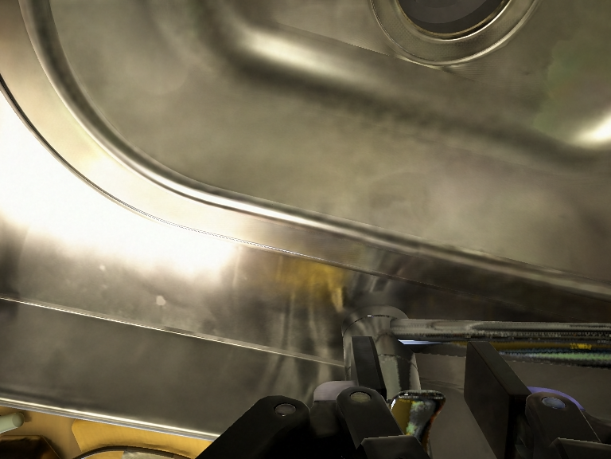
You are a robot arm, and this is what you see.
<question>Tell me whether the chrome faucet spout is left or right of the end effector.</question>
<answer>right</answer>
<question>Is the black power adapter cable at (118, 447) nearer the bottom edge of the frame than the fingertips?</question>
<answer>Yes</answer>
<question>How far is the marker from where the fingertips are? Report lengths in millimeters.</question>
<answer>361</answer>
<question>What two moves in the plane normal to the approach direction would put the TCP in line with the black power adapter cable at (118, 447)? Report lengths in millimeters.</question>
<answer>194 left, then 163 down</answer>
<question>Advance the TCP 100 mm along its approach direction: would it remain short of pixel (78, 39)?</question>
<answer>No</answer>
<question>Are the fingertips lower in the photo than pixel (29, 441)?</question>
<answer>No</answer>
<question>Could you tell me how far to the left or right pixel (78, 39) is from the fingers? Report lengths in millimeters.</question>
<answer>146 left</answer>
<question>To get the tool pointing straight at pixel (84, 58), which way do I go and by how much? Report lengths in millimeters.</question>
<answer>145 left, then 114 up</answer>
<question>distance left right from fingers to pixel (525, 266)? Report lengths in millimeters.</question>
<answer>85 right</answer>
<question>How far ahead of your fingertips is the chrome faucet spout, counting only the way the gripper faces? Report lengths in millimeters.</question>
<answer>46</answer>
